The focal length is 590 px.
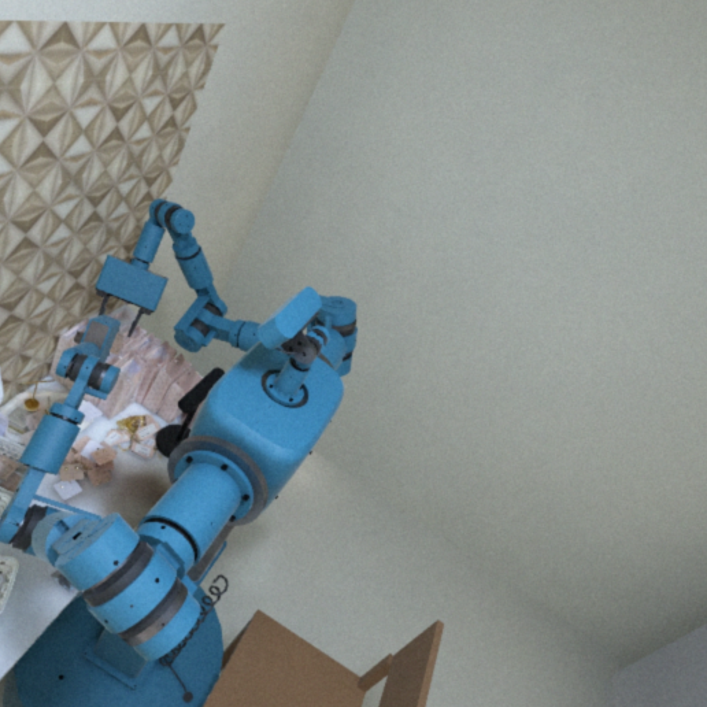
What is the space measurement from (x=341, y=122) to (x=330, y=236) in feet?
1.427

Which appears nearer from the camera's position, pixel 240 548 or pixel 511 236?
pixel 511 236

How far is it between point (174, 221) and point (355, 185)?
1.068 metres

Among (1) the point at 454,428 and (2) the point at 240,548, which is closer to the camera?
(2) the point at 240,548

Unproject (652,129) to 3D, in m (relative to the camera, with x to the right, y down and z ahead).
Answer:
(0.954, -0.713, 1.861)

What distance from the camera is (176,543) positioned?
2.645 ft

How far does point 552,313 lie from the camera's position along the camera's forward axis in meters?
2.240

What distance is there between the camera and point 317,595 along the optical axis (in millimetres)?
2391

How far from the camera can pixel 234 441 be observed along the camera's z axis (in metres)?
0.941

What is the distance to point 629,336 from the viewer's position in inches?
86.00

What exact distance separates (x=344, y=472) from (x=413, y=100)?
175.2 cm

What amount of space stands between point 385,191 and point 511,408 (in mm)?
1048

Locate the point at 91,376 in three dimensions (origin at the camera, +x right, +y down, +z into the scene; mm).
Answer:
(-495, 43, 1123)

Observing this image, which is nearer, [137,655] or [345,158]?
[137,655]

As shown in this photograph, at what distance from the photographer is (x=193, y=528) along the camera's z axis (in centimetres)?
83.2

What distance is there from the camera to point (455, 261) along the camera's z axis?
2272mm

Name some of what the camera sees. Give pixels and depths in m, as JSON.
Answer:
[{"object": "pink paper gift bag", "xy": [165, 351], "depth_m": 1.720}]

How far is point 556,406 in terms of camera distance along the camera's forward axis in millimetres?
2415
